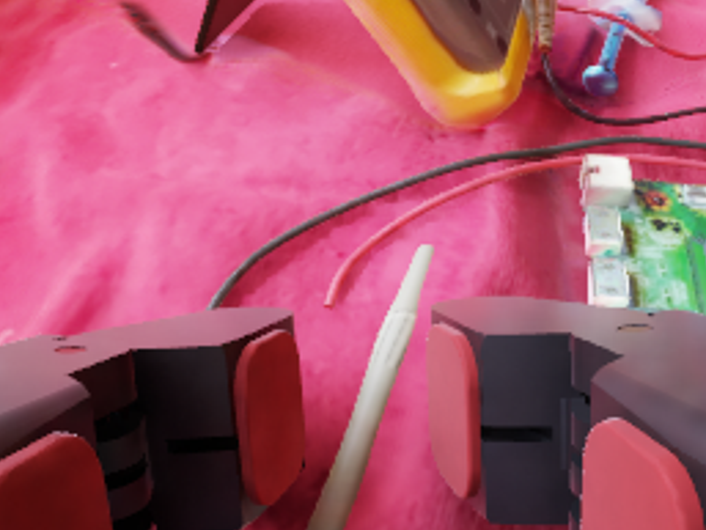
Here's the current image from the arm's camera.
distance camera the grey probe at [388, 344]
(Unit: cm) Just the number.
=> 17.6
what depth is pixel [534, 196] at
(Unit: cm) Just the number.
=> 21.6
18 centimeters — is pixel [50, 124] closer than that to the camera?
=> No
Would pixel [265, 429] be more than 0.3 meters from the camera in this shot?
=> No
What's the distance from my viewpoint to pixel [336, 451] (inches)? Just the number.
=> 6.5
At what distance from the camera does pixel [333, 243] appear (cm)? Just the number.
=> 21.5
